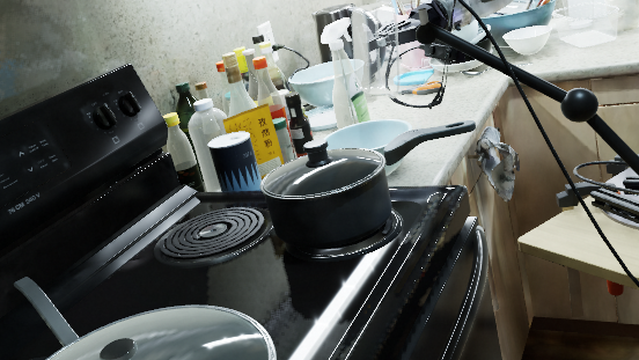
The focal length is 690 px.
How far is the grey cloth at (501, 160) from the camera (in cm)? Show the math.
True size ≈ 8.6 cm
Edge pixels: (483, 175), (514, 151)
Size in pixels = √((514 - 483)² + (175 - 151)²) = 39 px
Distance = focal length × true size / size in pixels = 690 × 8.6 / 39 = 152.2 cm
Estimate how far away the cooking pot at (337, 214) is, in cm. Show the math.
True size ≈ 18.0 cm
Edge pixels: (273, 227), (391, 200)
Size in pixels = √((391 - 273)² + (227 - 200)²) = 121 px
Distance = focal length × true size / size in pixels = 690 × 18.0 / 121 = 102.6 cm
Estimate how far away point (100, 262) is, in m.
1.166
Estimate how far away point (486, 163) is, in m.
1.642
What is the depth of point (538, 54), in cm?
190.3
